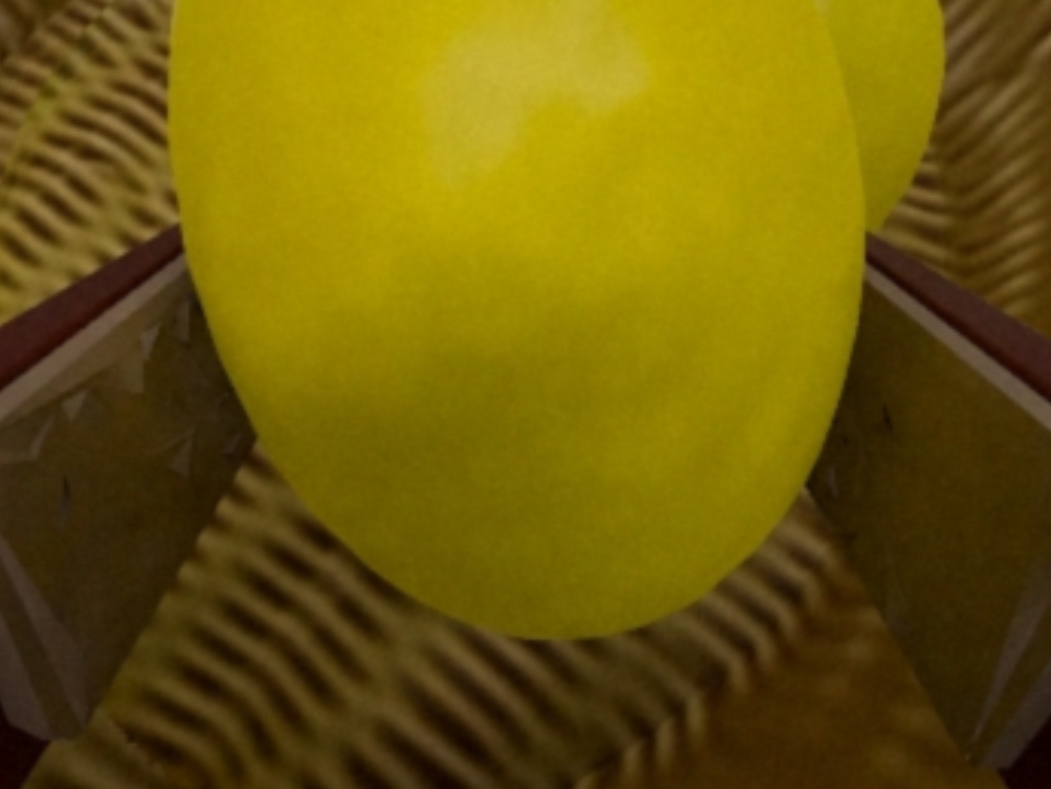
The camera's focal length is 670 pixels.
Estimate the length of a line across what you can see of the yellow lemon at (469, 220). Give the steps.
Physical span: about 4.6 cm
Endpoints: (180, 220), (864, 220)
Span in the image = 864 - 180 = 684 px
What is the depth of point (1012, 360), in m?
0.042
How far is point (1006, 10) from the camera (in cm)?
13.5
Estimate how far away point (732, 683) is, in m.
0.098
